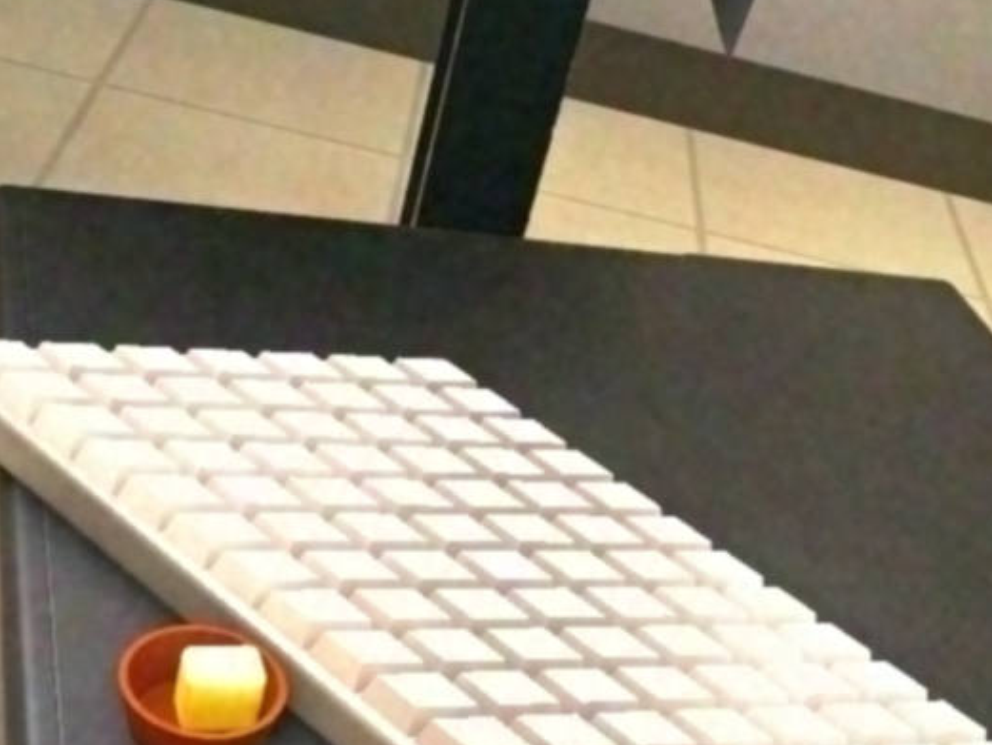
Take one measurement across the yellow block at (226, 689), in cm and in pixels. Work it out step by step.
Physical size ≈ 2.3 cm
Endpoints: (175, 689), (264, 689)
Size in pixels = 264 - 175 = 89 px
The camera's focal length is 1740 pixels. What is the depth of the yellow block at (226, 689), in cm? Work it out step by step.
Depth = focal length * physical size / size in pixels = 1740 * 2.3 / 89 = 45.0 cm
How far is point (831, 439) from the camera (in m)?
0.638
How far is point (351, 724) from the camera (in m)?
0.439
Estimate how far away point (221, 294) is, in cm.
61.8
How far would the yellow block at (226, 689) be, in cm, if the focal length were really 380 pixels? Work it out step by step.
Depth = focal length * physical size / size in pixels = 380 * 2.3 / 89 = 9.8 cm
